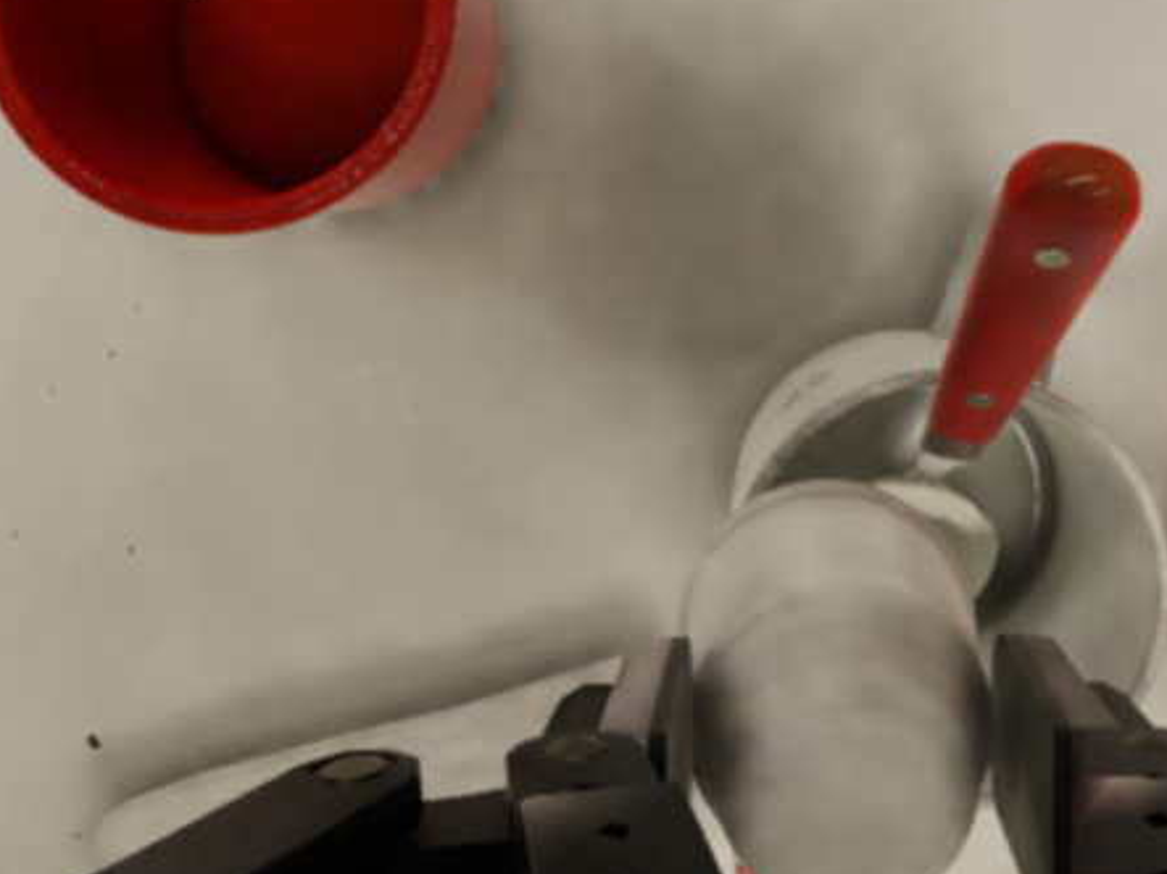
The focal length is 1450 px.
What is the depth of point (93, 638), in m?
0.363
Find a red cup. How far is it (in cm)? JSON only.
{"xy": [183, 1], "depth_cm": 34.6}
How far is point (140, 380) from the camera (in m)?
0.357
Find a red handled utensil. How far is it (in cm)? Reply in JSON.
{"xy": [1004, 319], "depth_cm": 21.9}
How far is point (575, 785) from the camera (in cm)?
12.2
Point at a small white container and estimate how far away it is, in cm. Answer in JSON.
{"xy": [804, 788], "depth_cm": 15.2}
